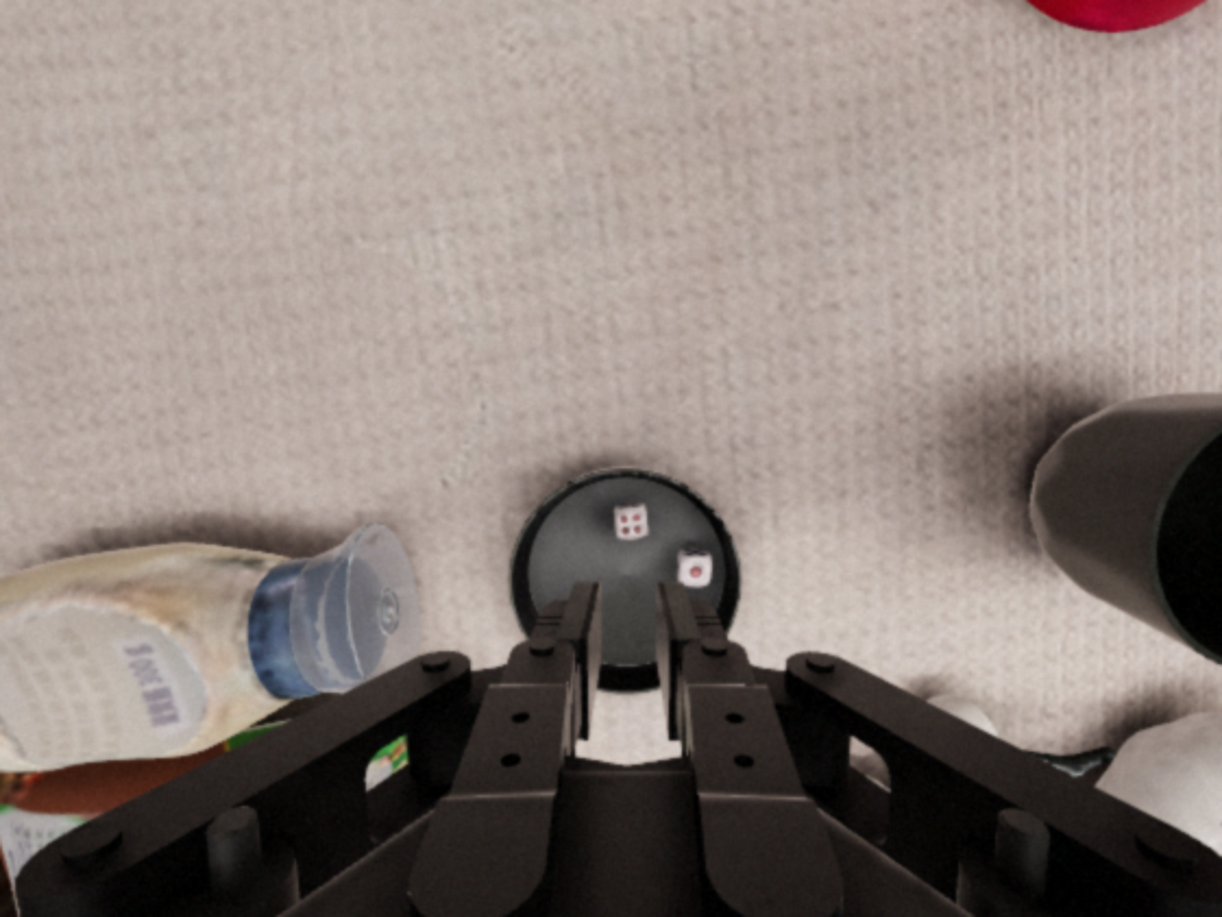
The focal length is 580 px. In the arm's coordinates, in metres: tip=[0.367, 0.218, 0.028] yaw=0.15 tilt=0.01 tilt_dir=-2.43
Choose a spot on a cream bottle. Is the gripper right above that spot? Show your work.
Cream bottle: pixel (49, 663)
Going straight down, the gripper lands at: (630, 551)
Gap right in the picture ≈ -0.173 m
Gap up in the picture ≈ -0.020 m
Picture right, in the arm's axes = (cos(yaw), sin(yaw)) = (cos(0.15), sin(0.15)) = (0.989, 0.149)
Picture up, in the arm's axes = (-sin(yaw), cos(yaw)) = (-0.149, 0.989)
Move = gap right × picture right + gap up × picture up = -0.173 × (0.989, 0.149) + (-0.020) × (-0.149, 0.989) = (-0.168, -0.046) m
Target = tip + move = (0.367, 0.218) + (-0.168, -0.046) = (0.199, 0.172) m
Length of the move = √((-0.168)² + (-0.046)²) = 0.174 m
Lined up (within 0.02 m)? 0.174 ≥ 0.02, so no
